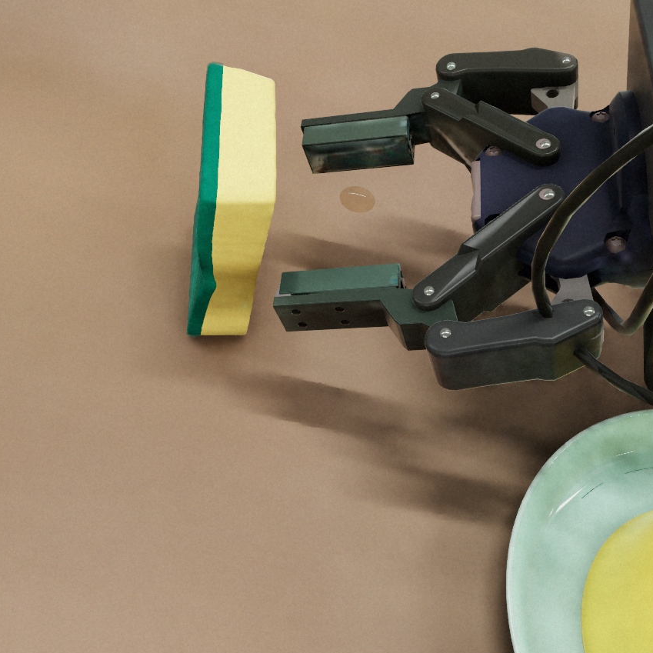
Input: How far off is the surface at column 415, row 251 from whoever took this picture?
[A] 42.1 cm
[B] 12.8 cm
[C] 28.3 cm
[D] 19.1 cm
Output: A
Input: Estimate how far from the lens the surface at column 67, row 550 is.
[A] 55.3 cm
[B] 31.2 cm
Output: B
Input: From this vantage point, how far off is the surface at column 331, row 264?
[A] 62.4 cm
[B] 40.8 cm
Output: B
Input: Can you see whether the surface at column 426, row 575 or the surface at column 593, row 390 is farther from the camera?
[A] the surface at column 426, row 575
[B] the surface at column 593, row 390
Output: B
